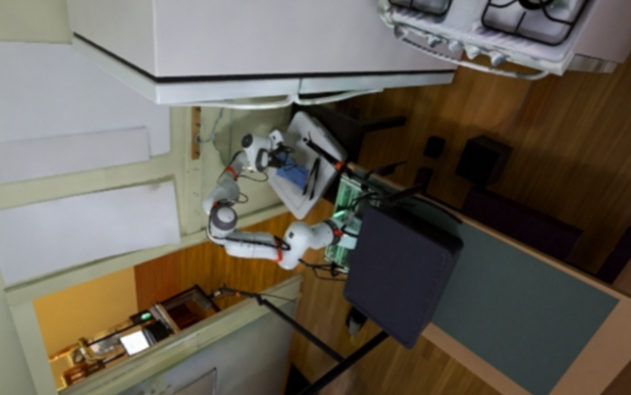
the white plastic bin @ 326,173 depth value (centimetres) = 213
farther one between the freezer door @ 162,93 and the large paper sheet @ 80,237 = large paper sheet
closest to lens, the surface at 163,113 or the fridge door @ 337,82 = fridge door @ 337,82
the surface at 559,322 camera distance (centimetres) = 131
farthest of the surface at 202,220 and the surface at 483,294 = surface at 202,220
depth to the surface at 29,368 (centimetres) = 186
